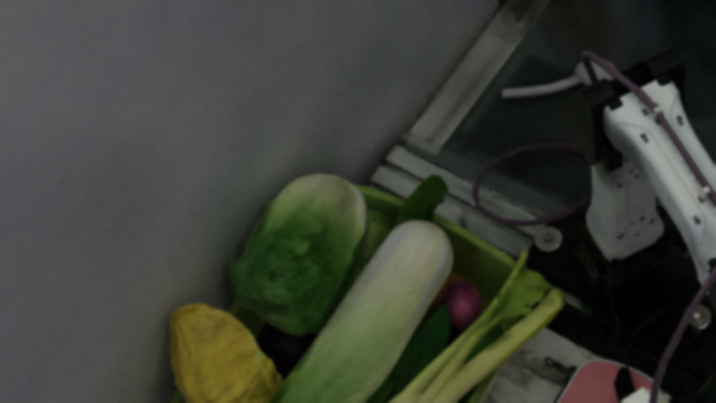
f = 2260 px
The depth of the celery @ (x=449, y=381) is 2.19 meters.
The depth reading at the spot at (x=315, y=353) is 2.21 meters.
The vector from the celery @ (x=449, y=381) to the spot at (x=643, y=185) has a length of 0.28 meters.
